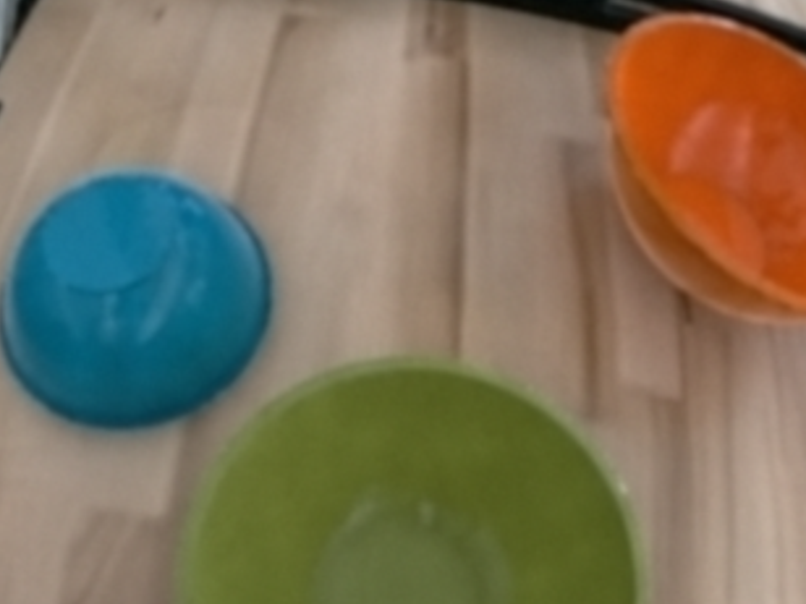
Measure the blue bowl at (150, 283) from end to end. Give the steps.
Real span ~ 13.7 cm
Edges: (74, 423), (193, 184)
Apparent span = sqrt((193 - 74)**2 + (423 - 184)**2) = 267 px
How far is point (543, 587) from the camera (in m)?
0.317
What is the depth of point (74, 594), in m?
0.327
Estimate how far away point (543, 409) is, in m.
0.291
